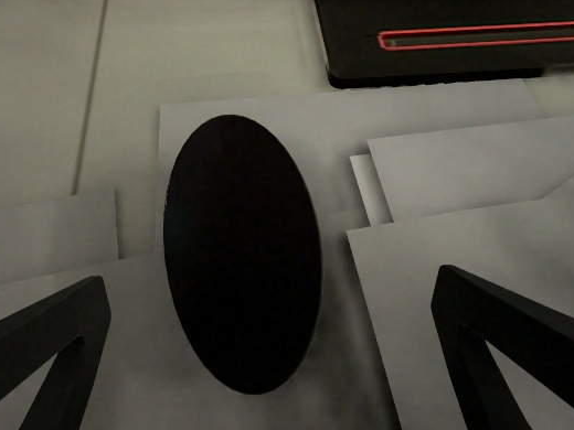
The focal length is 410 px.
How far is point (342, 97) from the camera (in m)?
0.23
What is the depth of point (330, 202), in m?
0.20
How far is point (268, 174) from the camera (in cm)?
16.2
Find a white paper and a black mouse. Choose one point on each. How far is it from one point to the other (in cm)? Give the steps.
White paper: at (480, 176), depth ≈ 19.1 cm
Black mouse: at (248, 190), depth ≈ 15.7 cm
Difference in the image plane ≈ 10.7 cm
Depth difference = 19.1 - 15.7 = 3.4 cm
Distance = sqrt(difference in the image plane^2 + depth difference^2) = sqrt(10.7^2 + 3.4^2) = 11.2 cm
